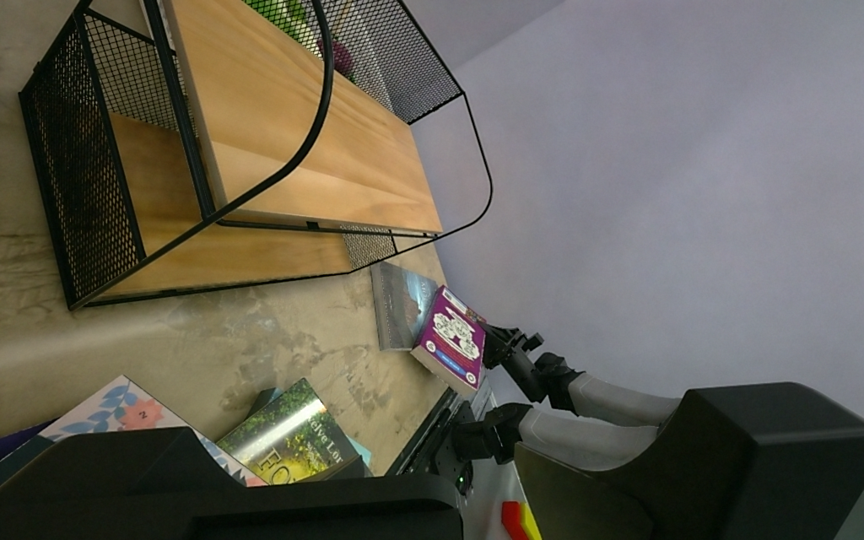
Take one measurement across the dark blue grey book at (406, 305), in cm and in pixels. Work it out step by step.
True size ≈ 14.6 cm
Edges: (402, 268), (412, 347)
Size in the image = sqrt((412 - 402)^2 + (347 - 268)^2) = 80 px
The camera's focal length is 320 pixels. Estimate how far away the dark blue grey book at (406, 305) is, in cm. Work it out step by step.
Depth = focal length * true size / size in the image = 320 * 14.6 / 80 = 58.4 cm
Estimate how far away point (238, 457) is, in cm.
24.7
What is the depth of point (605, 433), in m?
0.46
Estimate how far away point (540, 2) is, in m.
0.70
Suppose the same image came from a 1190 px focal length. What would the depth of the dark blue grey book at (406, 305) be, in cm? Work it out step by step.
Depth = focal length * true size / size in the image = 1190 * 14.6 / 80 = 217.2 cm
